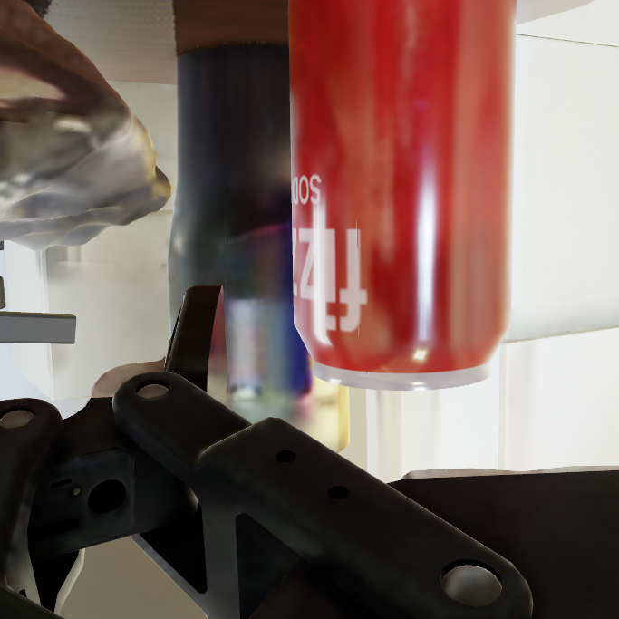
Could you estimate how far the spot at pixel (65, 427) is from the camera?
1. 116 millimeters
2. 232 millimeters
1
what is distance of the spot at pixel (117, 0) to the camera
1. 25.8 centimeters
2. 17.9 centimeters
1
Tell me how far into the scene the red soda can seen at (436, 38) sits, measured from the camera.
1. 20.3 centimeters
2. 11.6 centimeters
1
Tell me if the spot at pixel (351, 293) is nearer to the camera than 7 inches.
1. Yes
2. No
2
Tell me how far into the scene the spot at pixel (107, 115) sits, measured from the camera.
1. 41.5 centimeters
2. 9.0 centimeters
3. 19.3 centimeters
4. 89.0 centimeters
3
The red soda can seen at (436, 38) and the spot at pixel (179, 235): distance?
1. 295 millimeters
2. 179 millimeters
2
